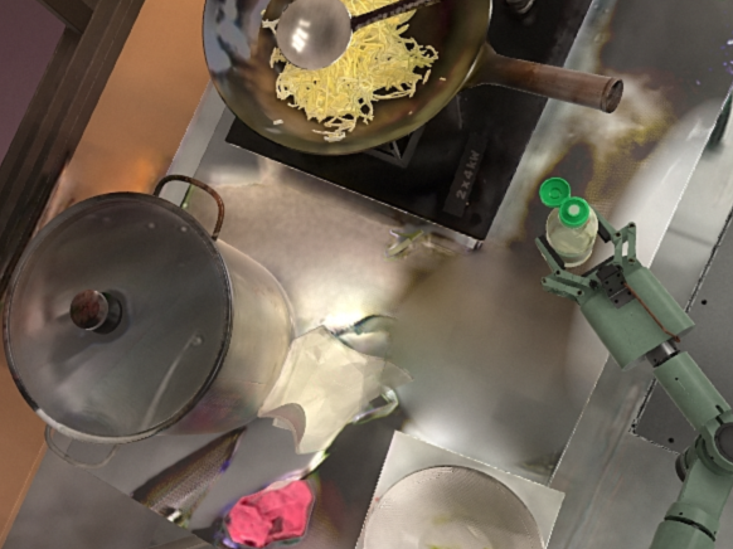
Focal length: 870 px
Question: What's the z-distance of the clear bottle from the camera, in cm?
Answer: 100.0 centimetres

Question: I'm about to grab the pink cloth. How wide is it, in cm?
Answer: 7.6 centimetres

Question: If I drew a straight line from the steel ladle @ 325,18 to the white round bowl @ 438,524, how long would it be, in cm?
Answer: 71.6 centimetres

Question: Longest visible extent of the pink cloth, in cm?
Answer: 14.2 centimetres

